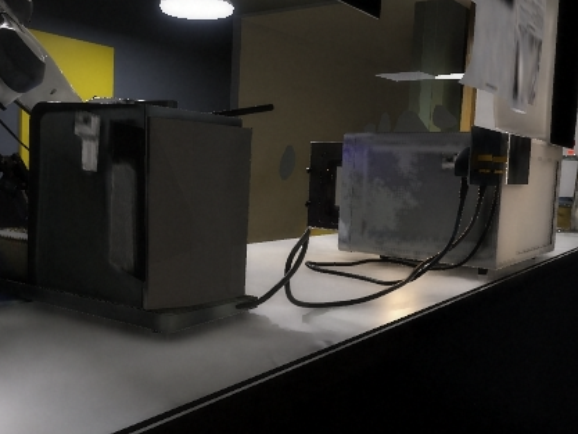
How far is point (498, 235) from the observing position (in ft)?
3.717

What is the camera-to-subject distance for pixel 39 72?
96.6cm

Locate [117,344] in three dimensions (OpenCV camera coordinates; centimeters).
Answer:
(-16.6, 12.3, 61.0)

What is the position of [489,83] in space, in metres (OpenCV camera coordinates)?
(0.298, -0.198, 0.994)

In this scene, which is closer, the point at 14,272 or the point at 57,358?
the point at 57,358

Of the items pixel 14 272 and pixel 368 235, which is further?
pixel 368 235

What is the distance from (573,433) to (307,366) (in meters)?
1.639

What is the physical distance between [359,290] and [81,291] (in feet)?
1.412

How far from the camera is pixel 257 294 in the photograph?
2.937ft

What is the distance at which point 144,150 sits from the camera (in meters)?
0.645

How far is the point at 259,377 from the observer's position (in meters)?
0.535

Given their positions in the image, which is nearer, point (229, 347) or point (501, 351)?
point (229, 347)

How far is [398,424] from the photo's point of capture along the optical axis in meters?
0.801

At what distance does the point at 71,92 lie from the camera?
136.3cm

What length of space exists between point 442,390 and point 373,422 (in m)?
0.228

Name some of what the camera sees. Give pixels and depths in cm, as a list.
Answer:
- black coffee machine (165,246): 66.3 cm
- power cord (305,235): 78.3 cm
- socket (485,142): 100.0 cm

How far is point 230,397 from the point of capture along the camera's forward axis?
1.625 ft

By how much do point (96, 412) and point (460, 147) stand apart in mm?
878
